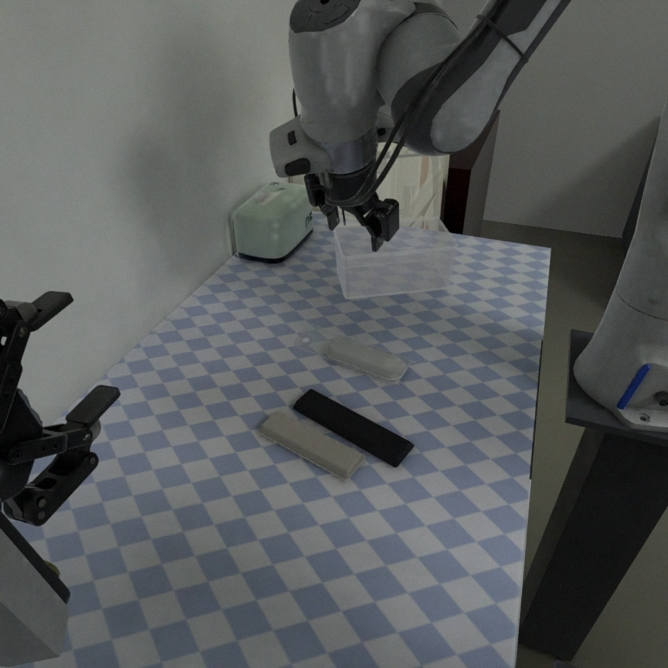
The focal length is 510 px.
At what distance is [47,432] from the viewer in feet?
1.131

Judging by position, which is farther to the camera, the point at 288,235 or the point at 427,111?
the point at 288,235

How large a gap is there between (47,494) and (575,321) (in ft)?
6.783

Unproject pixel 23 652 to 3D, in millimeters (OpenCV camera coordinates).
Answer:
(-147, 151, 244)

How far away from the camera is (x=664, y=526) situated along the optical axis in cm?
133.9

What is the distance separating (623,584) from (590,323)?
42.76 inches

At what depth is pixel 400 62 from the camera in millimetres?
491

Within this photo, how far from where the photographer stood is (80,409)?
379mm

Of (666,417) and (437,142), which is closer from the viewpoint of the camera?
(437,142)

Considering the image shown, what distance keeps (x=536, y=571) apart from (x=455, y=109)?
3.083 feet

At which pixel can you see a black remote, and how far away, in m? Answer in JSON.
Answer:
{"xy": [385, 441], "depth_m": 0.636}

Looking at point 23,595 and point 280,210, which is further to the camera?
point 280,210

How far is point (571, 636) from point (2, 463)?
3.686ft

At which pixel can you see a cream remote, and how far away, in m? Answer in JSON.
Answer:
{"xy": [323, 455], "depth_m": 0.621}

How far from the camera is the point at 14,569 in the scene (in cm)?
22.5

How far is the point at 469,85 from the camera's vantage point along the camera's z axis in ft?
1.505

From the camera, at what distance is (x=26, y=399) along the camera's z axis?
31.9 cm

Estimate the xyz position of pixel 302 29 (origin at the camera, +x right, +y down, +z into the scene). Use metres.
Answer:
(-0.029, -0.283, 0.476)

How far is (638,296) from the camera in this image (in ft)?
1.972
